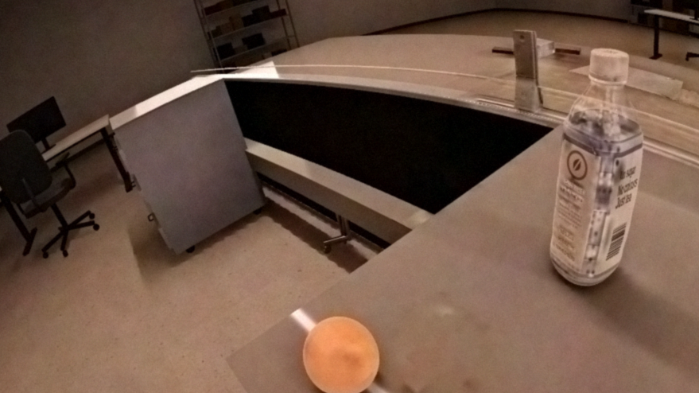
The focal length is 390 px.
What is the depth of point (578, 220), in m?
0.269
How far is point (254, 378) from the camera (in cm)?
30.9
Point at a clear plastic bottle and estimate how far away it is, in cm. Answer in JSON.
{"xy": [591, 177], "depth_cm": 23.8}
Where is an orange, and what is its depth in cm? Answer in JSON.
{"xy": [338, 340], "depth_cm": 25.1}
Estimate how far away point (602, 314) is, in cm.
27.4
